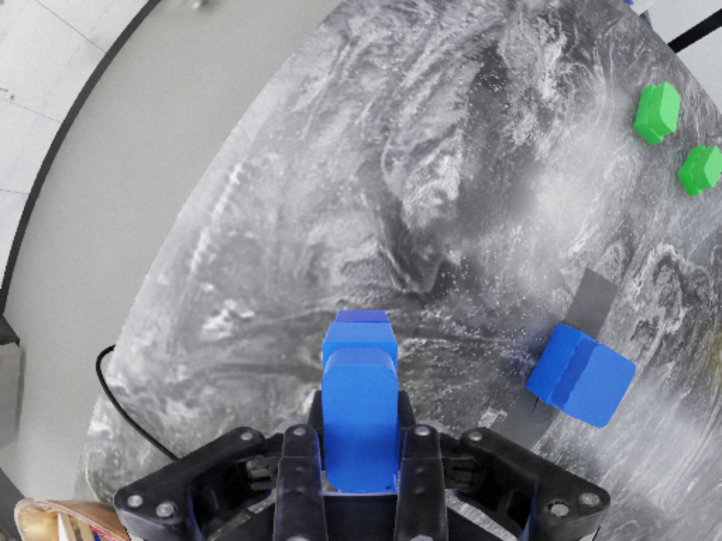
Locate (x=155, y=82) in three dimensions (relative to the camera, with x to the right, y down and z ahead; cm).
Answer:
(-93.0, -85.3, 118.9)

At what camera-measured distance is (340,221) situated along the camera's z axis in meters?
0.259

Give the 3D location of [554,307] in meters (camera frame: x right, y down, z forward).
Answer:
(0.168, 0.032, 0.263)

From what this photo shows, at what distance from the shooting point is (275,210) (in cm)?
25.9

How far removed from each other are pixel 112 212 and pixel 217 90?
704 millimetres

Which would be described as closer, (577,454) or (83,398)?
(577,454)

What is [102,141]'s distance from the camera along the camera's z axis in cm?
120.0

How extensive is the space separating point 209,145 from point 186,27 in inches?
26.91

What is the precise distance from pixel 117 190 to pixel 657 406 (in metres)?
1.780

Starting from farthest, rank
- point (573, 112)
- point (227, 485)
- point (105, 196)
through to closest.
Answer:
point (105, 196) → point (573, 112) → point (227, 485)

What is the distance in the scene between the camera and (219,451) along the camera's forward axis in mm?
93

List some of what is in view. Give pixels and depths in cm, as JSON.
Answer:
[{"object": "blue building block", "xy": [354, 451], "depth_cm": 12.1}, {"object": "green block", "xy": [655, 103], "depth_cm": 22.5}]

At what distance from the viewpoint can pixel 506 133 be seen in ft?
0.837

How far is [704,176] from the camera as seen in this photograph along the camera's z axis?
0.221 metres

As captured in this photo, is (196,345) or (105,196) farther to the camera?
(105,196)

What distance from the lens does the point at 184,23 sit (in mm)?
1173

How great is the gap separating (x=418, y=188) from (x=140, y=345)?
0.923ft

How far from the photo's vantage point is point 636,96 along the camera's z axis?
0.252 meters
